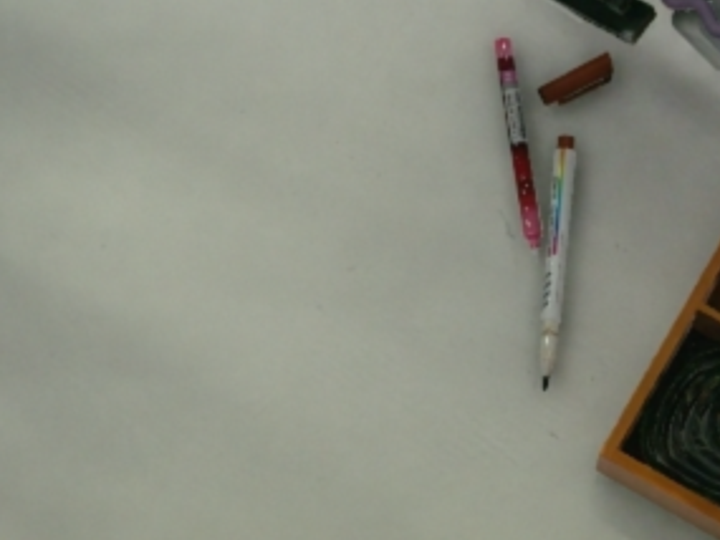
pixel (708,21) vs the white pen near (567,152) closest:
pixel (708,21)
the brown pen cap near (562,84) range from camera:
4 ft
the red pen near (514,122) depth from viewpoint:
4 ft
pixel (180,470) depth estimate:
4 ft
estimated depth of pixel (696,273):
4 ft
